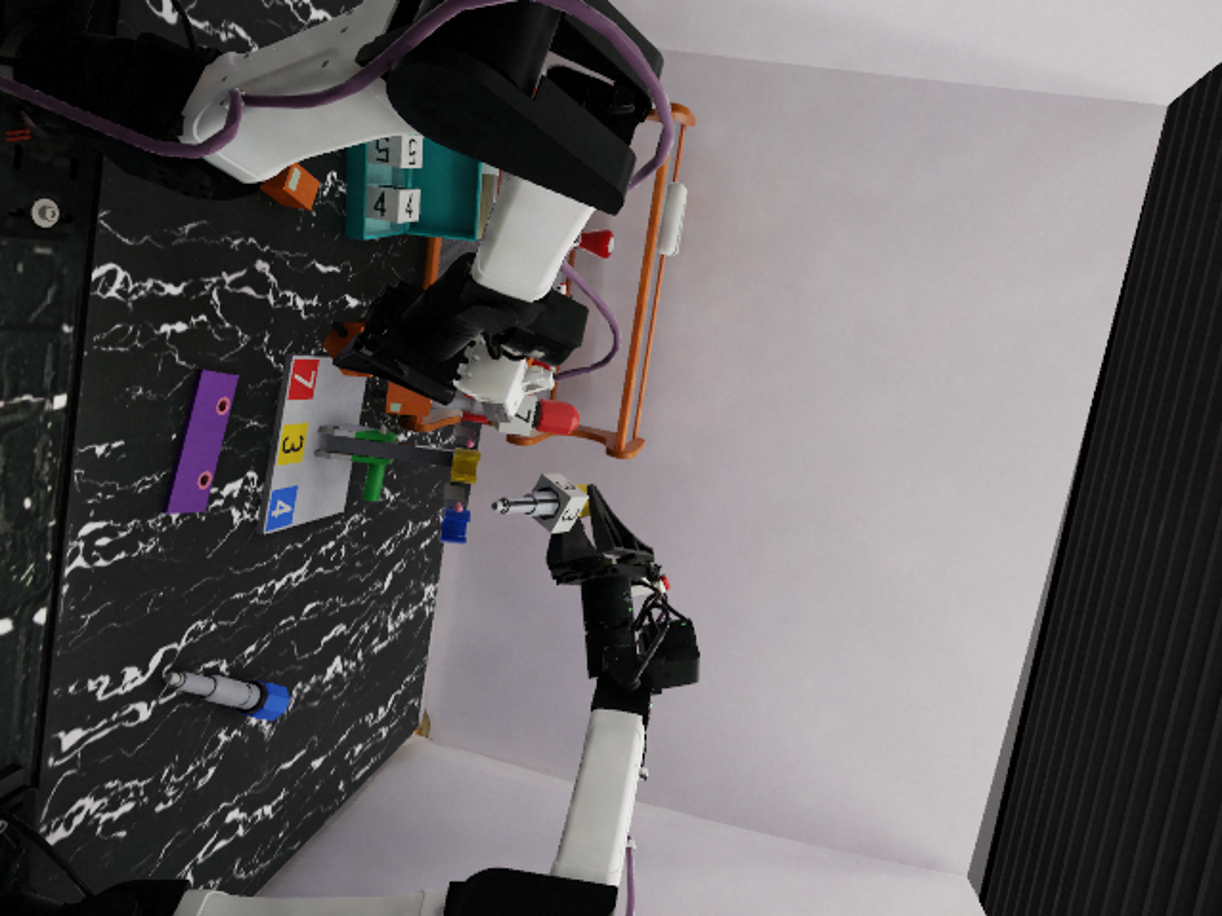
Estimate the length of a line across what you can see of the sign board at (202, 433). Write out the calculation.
Actual span ≈ 12.8 cm
Edge pixels: (183, 512), (217, 373)
Span in pixels = √((217 − 183)² + (512 − 373)²) = 143 px
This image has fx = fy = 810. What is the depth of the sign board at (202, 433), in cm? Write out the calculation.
Distance from the camera = focal length × actual span / span in pixels = 810 × 12.8 / 143 = 72.5 cm
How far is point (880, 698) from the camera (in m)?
1.267
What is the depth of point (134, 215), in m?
0.631
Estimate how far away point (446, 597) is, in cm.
139.8
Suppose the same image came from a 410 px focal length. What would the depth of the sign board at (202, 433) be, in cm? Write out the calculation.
Distance from the camera = focal length × actual span / span in pixels = 410 × 12.8 / 143 = 36.7 cm
